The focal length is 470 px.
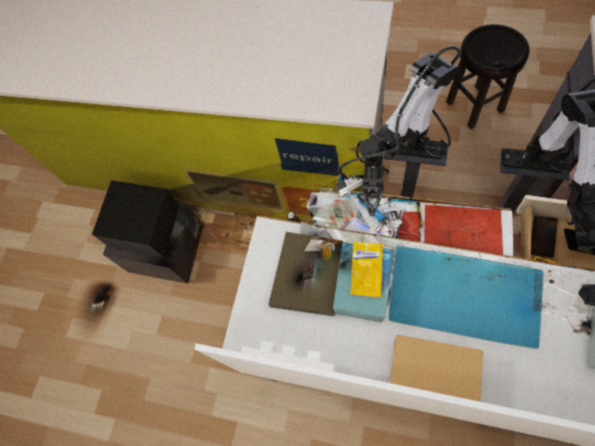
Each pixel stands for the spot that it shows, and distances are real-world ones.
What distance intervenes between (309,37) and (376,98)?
395 mm

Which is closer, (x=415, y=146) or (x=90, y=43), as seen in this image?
(x=415, y=146)

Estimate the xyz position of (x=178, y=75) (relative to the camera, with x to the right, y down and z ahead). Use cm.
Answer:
(-44.7, -55.5, 177.5)

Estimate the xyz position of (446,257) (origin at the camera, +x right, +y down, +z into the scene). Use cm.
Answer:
(47.9, 11.2, 151.2)

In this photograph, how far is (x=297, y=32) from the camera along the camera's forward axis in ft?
5.931

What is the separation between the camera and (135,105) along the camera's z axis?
1743mm

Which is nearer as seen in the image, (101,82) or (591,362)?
(591,362)

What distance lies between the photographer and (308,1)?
1877mm

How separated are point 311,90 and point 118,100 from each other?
2.367 feet

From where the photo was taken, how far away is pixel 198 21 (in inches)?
74.60

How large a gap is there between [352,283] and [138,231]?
1.097 m

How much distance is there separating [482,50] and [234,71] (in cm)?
125.4

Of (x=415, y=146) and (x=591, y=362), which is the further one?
(x=415, y=146)

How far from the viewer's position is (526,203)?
1610 mm

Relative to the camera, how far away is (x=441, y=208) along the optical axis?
5.385 feet

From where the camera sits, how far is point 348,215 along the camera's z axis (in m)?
1.654

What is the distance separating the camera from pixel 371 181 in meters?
1.427
